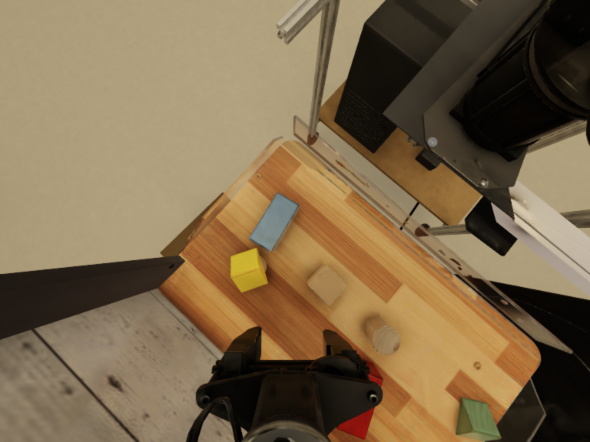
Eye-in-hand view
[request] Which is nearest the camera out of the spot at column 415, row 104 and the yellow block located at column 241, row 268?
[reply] yellow block located at column 241, row 268
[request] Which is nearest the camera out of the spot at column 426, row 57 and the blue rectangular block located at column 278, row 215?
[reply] blue rectangular block located at column 278, row 215
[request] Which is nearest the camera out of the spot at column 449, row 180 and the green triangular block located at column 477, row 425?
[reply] green triangular block located at column 477, row 425
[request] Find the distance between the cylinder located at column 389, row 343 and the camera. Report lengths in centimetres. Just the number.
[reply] 21.8
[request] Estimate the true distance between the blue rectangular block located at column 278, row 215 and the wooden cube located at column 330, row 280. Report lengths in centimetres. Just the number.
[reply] 8.9
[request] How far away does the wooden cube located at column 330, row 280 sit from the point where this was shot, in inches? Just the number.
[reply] 8.9
